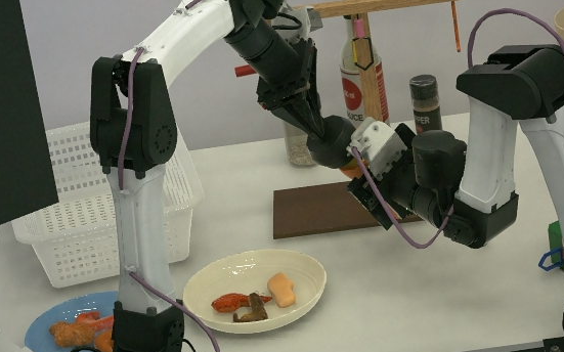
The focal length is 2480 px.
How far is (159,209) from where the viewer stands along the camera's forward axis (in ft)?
10.265

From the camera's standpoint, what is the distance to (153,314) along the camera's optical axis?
3.134 meters

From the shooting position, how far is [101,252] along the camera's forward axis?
143.31 inches

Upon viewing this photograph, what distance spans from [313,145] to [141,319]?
0.392 metres

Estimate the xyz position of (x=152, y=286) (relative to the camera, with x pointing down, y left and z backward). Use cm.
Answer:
(13.9, 16.4, -313.4)

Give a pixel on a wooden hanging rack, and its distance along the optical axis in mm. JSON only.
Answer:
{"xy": [362, 40], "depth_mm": 3585}

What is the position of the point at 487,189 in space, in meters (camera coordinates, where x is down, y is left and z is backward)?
(0.018, -0.265, -3.200)

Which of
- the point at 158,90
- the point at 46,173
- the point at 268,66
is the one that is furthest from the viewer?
the point at 268,66

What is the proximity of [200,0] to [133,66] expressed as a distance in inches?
6.31

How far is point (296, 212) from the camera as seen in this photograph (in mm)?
3650

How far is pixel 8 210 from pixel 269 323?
652mm

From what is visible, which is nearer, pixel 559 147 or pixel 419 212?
pixel 559 147

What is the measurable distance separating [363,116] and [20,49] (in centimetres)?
109.5

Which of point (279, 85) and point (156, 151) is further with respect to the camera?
point (279, 85)

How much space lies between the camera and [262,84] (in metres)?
3.341

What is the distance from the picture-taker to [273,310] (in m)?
3.413

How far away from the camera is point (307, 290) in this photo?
135.81 inches

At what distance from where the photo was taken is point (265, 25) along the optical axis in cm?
328.1

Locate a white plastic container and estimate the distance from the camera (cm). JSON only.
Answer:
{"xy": [40, 240], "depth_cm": 348.1}
